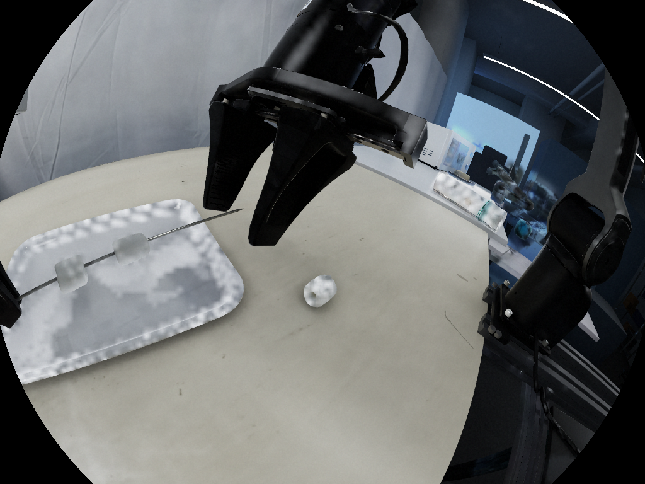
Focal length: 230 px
> Which of pixel (x=328, y=181) and pixel (x=524, y=327) is the camera farther from?
pixel (x=524, y=327)
> Tell me the distance between the camera and pixel (x=259, y=244). (in inches)
4.9 inches
> How far away does pixel (x=148, y=234) sit from the point where this was shot in inches?
7.7 inches
> Where along the depth axis is pixel (x=490, y=268), counting from the camera in inches?
51.4 inches
> How far is pixel (x=472, y=449) from where the picture was taken in inches?
22.1 inches
> Tell me the distance between the camera and pixel (x=195, y=394). (in inches)
4.0 inches
> Straight-line distance, pixel (x=524, y=327) to pixel (x=195, y=394) in inches?
12.0 inches
